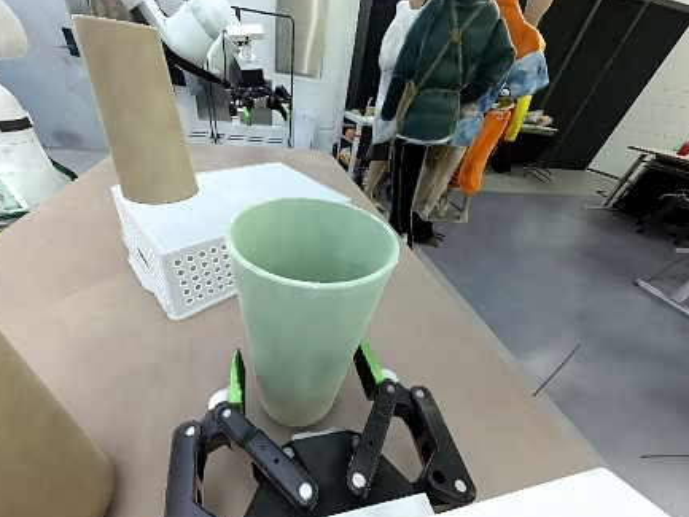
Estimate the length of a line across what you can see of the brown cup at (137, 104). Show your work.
Actual span ≈ 7.5 cm
Edges: (100, 115), (174, 94)
Apparent span = sqrt((174 - 100)^2 + (115 - 94)^2) = 77 px
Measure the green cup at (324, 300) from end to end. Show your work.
Actual span ≈ 12.2 cm
Edges: (300, 195), (343, 379)
Apparent span = sqrt((343 - 300)^2 + (379 - 195)^2) = 189 px
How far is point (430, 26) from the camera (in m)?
1.431
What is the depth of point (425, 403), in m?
0.160
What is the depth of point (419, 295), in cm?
35.2
